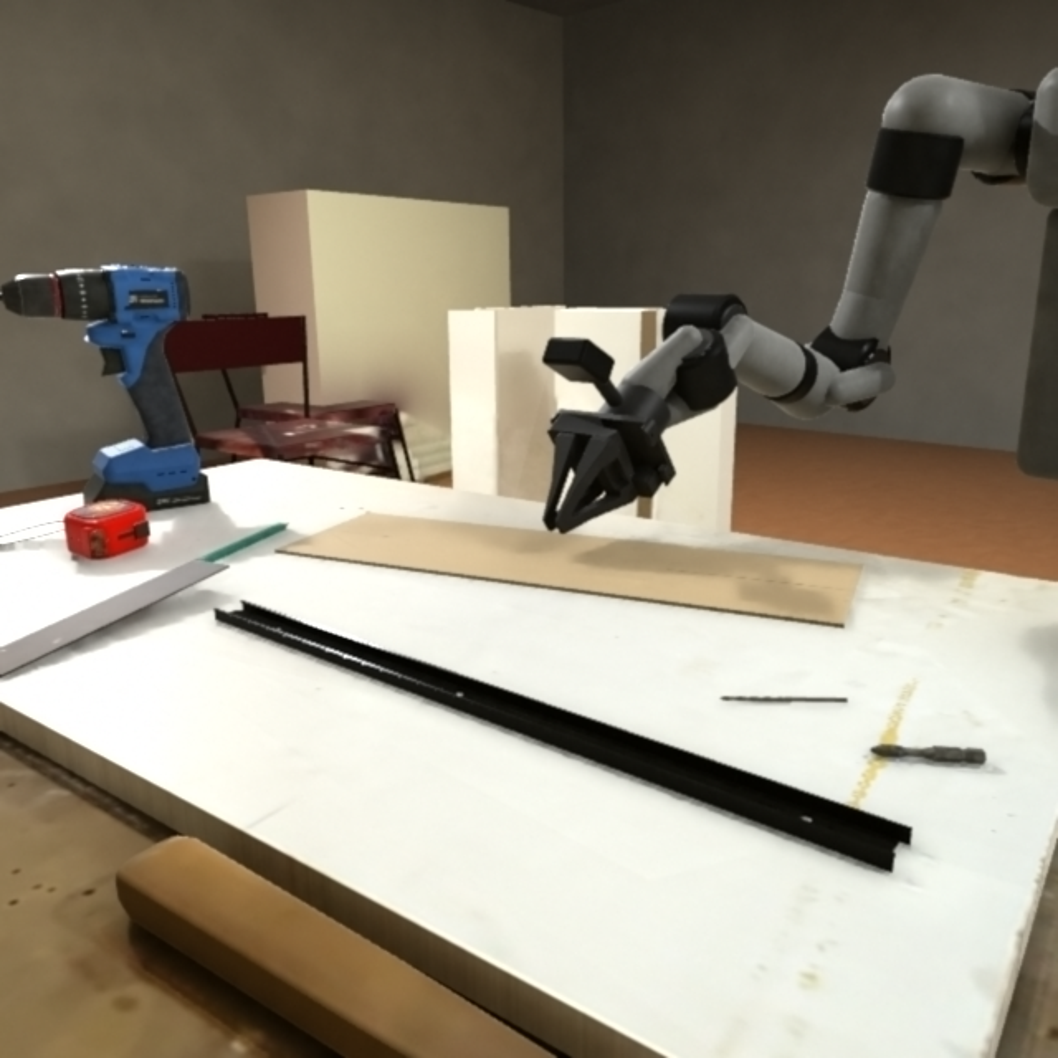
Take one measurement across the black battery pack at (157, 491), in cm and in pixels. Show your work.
Physical size ≈ 12.2 cm
Edges: (82, 493), (209, 491)
Apparent size = √((209 - 82)² + (493 - 491)²) = 127 px
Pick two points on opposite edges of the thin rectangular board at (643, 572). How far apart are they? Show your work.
Physical size ≈ 45.1 cm
Edges: (307, 535), (854, 596)
Apparent size = √((854 - 307)² + (596 - 535)²) = 550 px
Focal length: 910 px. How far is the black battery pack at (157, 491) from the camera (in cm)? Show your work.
Depth = focal length · physical size / apparent size = 910 · 12.2 / 127 = 87.4 cm
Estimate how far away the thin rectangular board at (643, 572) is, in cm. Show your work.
Depth = focal length · physical size / apparent size = 910 · 45.1 / 550 = 74.6 cm
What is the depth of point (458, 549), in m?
0.751
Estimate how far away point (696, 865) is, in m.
0.345
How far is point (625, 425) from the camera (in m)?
0.736
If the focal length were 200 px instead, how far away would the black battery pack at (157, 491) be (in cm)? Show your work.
Depth = focal length · physical size / apparent size = 200 · 12.2 / 127 = 19.2 cm
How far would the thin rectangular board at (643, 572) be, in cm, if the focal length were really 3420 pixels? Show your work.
Depth = focal length · physical size / apparent size = 3420 · 45.1 / 550 = 280.4 cm
